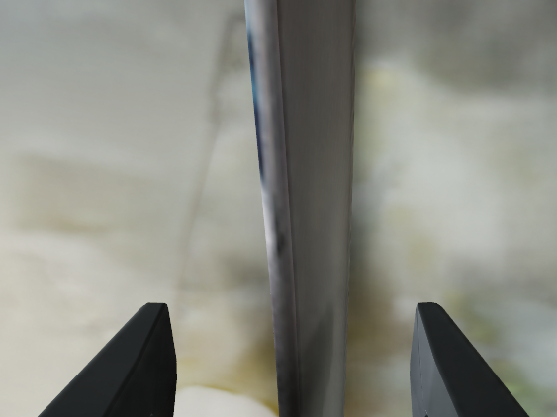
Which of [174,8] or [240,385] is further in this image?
[240,385]

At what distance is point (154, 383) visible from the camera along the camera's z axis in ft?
0.33

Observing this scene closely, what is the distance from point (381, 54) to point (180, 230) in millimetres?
44

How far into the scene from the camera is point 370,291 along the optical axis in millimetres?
134

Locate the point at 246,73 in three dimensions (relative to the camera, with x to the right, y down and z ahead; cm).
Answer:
(-0.4, -1.9, 11.0)

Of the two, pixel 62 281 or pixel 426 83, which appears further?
pixel 62 281

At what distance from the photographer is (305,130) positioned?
0.288 ft

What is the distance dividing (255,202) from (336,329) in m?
0.02

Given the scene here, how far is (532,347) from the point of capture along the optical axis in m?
0.14

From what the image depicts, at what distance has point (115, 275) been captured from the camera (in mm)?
134

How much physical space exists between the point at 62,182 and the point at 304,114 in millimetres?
52

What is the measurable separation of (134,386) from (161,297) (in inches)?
1.91

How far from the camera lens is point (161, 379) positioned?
10.4cm

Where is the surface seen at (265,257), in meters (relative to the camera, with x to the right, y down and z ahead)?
(-0.002, 0.008, 0.131)

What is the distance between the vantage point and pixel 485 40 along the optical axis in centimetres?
10.5

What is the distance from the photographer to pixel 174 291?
136 mm

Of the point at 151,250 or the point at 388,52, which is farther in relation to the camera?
the point at 151,250
